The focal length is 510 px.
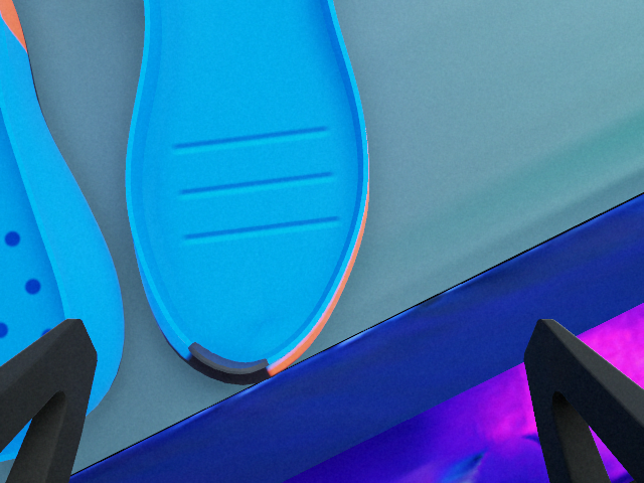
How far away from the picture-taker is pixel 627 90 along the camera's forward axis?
0.207m

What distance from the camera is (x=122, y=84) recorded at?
206mm

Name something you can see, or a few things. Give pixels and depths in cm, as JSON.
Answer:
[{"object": "blue shoe sole", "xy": [205, 113], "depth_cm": 18.8}]

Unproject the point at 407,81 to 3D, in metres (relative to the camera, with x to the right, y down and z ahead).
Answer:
(0.035, -0.065, 0.207)

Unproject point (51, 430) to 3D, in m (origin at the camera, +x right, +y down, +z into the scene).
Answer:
(-0.054, 0.038, 0.101)

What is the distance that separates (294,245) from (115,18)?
0.397 ft

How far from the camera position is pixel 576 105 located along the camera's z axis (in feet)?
0.678

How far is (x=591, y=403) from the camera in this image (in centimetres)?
8.9

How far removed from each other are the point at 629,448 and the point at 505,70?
16.6 centimetres

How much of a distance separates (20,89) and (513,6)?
0.640 feet

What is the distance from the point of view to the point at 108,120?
206mm

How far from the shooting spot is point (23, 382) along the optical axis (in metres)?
0.089

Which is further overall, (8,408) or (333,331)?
(333,331)

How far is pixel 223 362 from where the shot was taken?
0.165 meters

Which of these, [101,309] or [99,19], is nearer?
[101,309]

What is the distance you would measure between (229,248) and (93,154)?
7.2cm

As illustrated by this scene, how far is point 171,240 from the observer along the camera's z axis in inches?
7.37

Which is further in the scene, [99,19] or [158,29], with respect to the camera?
[99,19]
